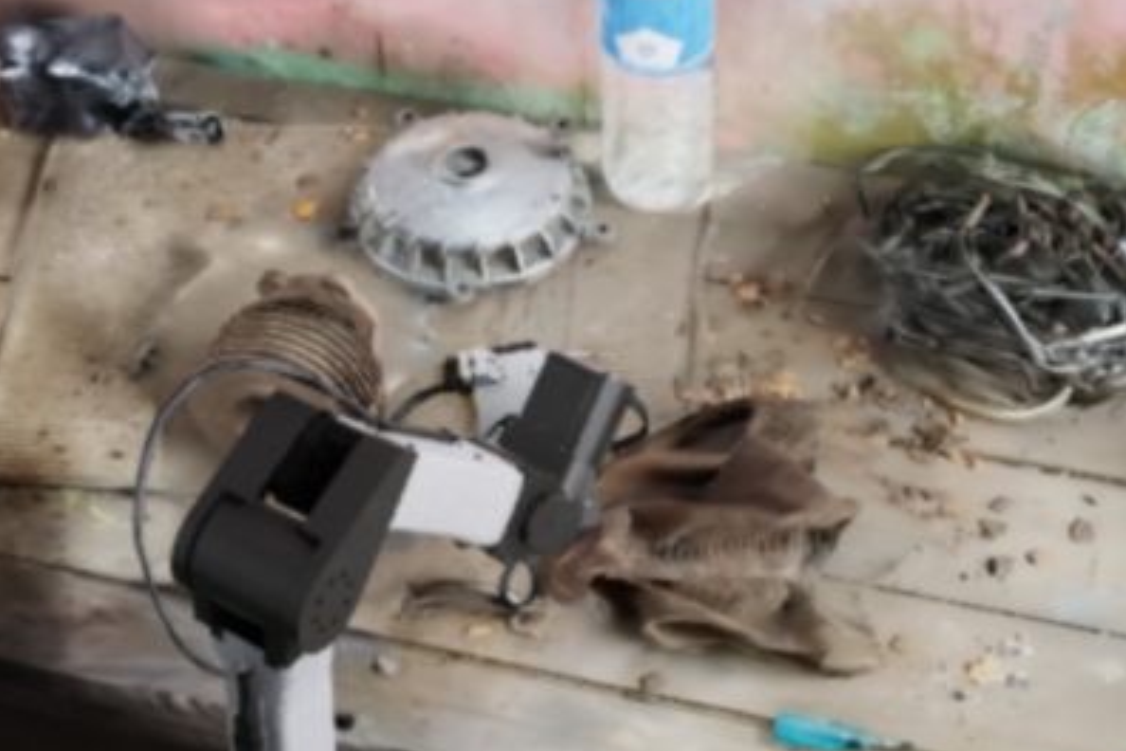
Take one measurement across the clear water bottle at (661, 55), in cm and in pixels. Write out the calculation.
Physical span ≈ 8.7 cm
Edge pixels: (599, 55), (712, 55)
Span in pixels = 712 - 599 = 113 px
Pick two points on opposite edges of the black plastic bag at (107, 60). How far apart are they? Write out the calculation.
Physical span ≈ 10.2 cm
Edge pixels: (104, 133), (110, 14)
Span in pixels = √((110 - 104)² + (133 - 14)²) = 119 px
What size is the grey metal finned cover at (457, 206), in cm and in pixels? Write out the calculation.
Physical span ≈ 19.0 cm
Edge pixels: (349, 206), (587, 206)
Span in pixels = 587 - 349 = 238 px
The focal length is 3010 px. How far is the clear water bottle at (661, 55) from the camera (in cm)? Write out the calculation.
Distance = focal length · physical span / span in pixels = 3010 · 8.7 / 113 = 231.7 cm
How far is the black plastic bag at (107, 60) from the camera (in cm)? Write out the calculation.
Distance = focal length · physical span / span in pixels = 3010 · 10.2 / 119 = 258.0 cm
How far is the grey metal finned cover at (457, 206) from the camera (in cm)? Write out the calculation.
Distance = focal length · physical span / span in pixels = 3010 · 19.0 / 238 = 240.3 cm
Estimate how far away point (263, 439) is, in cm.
169.9
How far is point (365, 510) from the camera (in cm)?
166.0
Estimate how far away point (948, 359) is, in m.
2.244
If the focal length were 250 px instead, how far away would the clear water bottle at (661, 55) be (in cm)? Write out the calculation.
Distance = focal length · physical span / span in pixels = 250 · 8.7 / 113 = 19.2 cm
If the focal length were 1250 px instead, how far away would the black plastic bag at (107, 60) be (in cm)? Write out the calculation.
Distance = focal length · physical span / span in pixels = 1250 · 10.2 / 119 = 107.1 cm
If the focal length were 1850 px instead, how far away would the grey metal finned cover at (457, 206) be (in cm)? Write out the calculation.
Distance = focal length · physical span / span in pixels = 1850 · 19.0 / 238 = 147.7 cm
